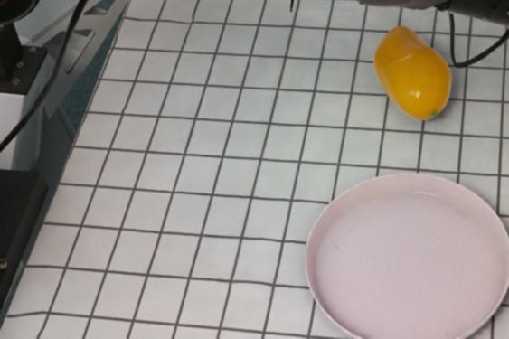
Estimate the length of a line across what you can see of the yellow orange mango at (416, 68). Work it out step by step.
Physical span: about 6.6 cm
Edges: (388, 97), (435, 50)
Span in the image = sqrt((435 - 388)^2 + (97 - 50)^2) = 66 px
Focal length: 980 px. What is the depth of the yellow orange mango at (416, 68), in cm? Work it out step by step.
Depth = focal length * physical span / span in the image = 980 * 6.6 / 66 = 98.0 cm
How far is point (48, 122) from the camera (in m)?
1.33
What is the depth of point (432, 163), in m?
0.96
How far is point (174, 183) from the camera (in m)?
0.96
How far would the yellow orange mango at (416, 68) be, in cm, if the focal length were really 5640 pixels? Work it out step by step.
Depth = focal length * physical span / span in the image = 5640 * 6.6 / 66 = 564.0 cm
